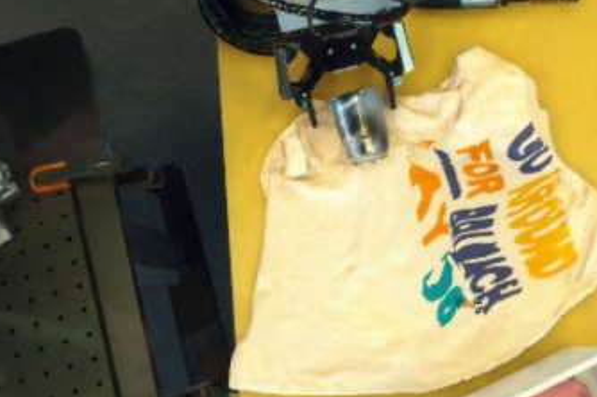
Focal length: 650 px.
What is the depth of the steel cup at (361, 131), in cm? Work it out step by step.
True span: about 8.5 cm
Edge pixels: (353, 91), (368, 164)
Span in pixels = sqrt((368 - 353)^2 + (164 - 91)^2) = 75 px
Distance = focal length * true span / span in pixels = 650 * 8.5 / 75 = 73.7 cm
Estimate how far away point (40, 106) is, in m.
0.735
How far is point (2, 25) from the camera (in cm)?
167.1
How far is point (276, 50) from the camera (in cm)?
69.0
